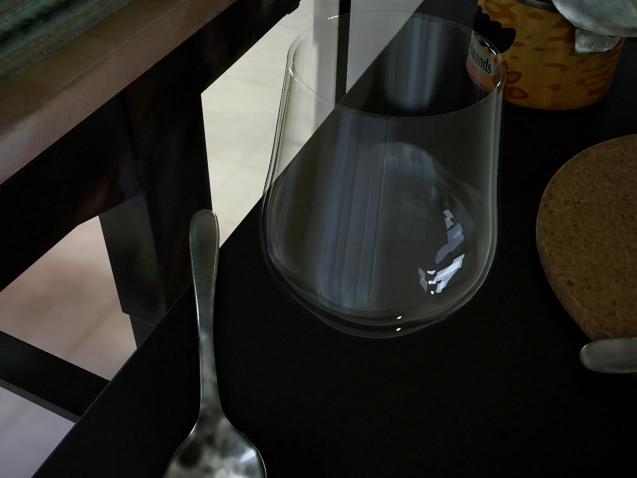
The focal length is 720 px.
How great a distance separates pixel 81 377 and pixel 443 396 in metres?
0.858

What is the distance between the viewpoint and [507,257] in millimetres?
317

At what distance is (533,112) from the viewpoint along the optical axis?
0.402 meters

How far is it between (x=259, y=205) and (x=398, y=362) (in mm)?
108

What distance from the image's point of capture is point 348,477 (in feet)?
0.783

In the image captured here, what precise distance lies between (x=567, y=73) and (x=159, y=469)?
11.34 inches

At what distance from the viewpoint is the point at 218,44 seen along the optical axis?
61.4 cm

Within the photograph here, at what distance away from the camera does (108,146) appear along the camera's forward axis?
1.719ft

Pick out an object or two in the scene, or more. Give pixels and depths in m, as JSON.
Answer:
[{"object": "silver spoon", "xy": [202, 452], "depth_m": 0.241}, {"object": "clear stemless glass", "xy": [405, 227], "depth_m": 0.221}]

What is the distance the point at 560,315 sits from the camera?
0.292 meters

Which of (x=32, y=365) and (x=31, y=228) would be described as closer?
(x=31, y=228)

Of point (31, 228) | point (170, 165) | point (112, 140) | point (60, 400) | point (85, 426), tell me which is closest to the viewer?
point (85, 426)

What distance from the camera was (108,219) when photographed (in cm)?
62.3

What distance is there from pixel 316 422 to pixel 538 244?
0.430ft

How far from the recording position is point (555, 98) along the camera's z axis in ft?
1.296

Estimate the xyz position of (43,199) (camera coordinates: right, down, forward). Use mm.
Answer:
(-184, -26, 479)

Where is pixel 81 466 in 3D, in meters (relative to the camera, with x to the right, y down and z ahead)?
(-0.079, 0.076, 0.240)

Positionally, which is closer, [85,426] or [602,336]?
[85,426]
